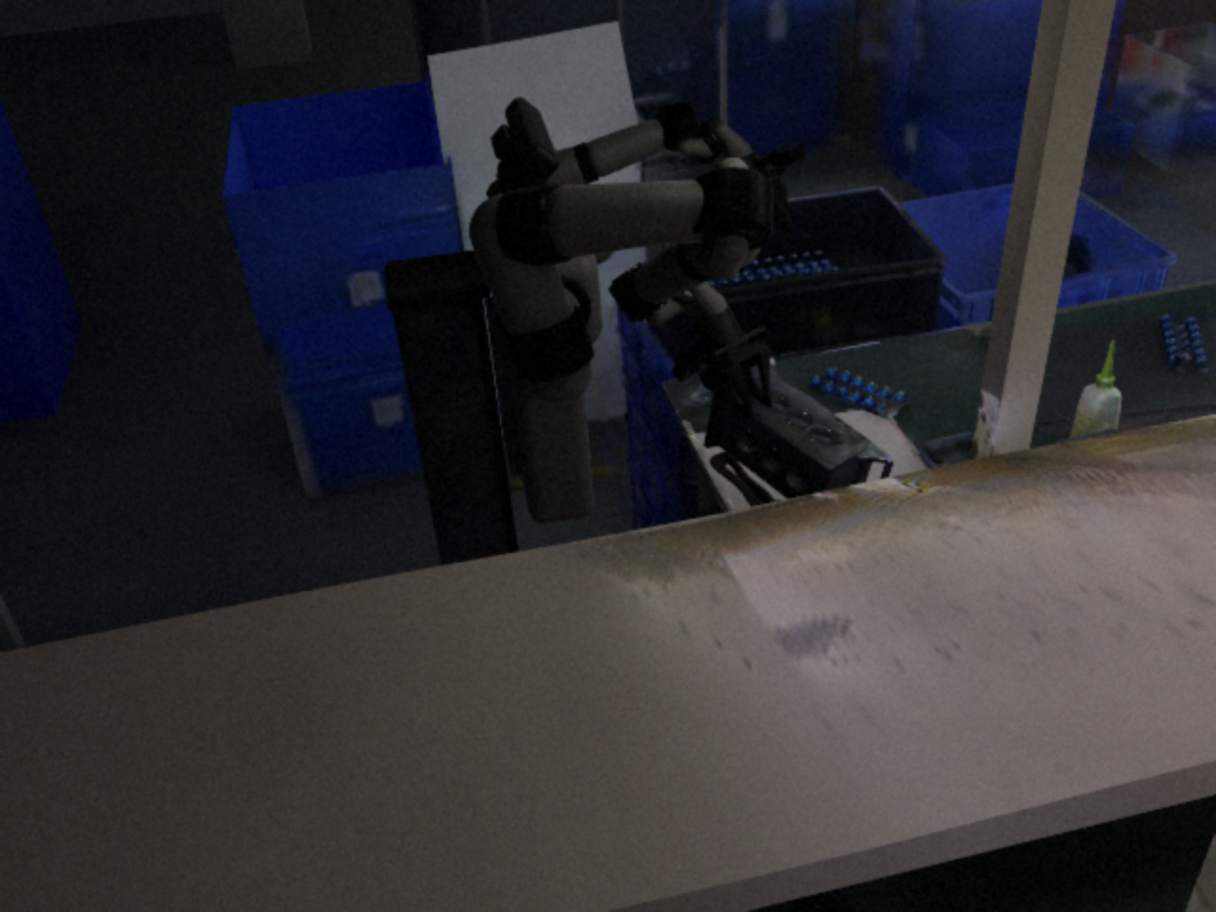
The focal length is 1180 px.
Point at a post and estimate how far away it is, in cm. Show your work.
Pixel: (1040, 202)
Opposite edges: (1007, 223), (1071, 234)
Span in pixels = √((1071 − 1007)² + (234 − 223)²) = 65 px
Real span ≈ 5.8 cm
Distance from the camera = focal length × real span / span in pixels = 1180 × 5.8 / 65 = 105.3 cm
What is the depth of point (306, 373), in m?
2.947
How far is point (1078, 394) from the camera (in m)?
2.017
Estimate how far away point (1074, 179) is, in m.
1.064
